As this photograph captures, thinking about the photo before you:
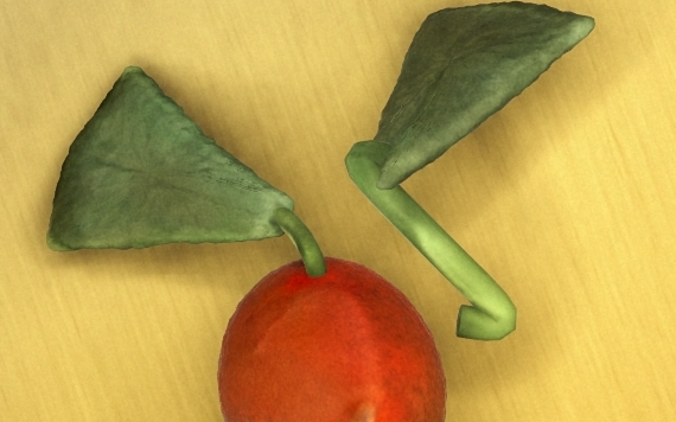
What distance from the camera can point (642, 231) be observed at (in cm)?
152.4

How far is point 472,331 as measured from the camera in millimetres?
1481

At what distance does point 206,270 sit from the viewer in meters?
1.53

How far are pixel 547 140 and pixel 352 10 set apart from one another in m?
0.07

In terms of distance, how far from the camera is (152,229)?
150.4cm

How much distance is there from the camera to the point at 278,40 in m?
1.53

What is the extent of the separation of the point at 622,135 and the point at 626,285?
4.8 centimetres

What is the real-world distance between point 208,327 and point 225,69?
83 mm

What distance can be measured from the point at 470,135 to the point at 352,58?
0.148 feet

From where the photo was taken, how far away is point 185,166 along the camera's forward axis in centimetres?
150.6

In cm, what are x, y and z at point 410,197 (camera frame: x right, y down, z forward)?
(2.2, -0.4, 147.4)

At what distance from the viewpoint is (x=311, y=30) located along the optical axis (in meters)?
1.53

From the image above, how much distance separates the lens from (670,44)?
152.9 centimetres

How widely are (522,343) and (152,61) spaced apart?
0.490 feet

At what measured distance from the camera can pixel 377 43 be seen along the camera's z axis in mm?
1533

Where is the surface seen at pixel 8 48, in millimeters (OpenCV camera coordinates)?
(-106, -52, 1538)

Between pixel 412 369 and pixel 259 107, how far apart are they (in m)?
0.12

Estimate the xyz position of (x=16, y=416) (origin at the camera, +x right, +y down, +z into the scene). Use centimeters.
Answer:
(-10.3, 6.6, 152.9)
